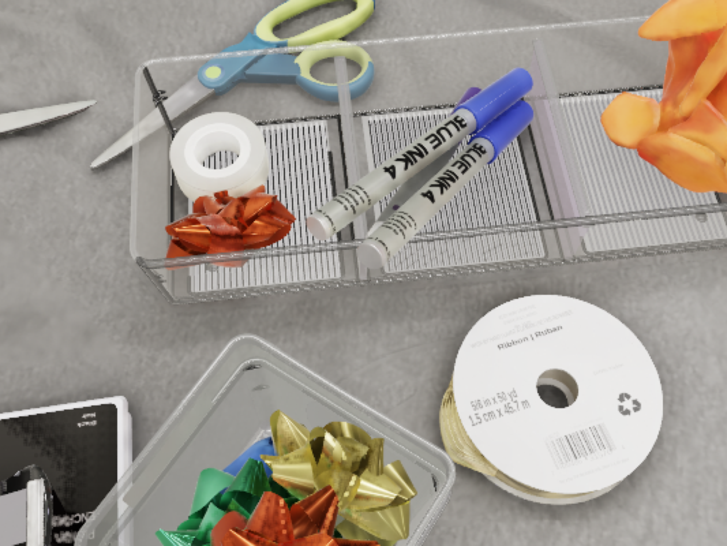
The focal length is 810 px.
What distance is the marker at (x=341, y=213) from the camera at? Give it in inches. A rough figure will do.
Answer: 15 in
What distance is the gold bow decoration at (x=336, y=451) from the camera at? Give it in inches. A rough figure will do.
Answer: 12 in
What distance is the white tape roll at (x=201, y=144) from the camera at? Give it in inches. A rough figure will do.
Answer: 18 in
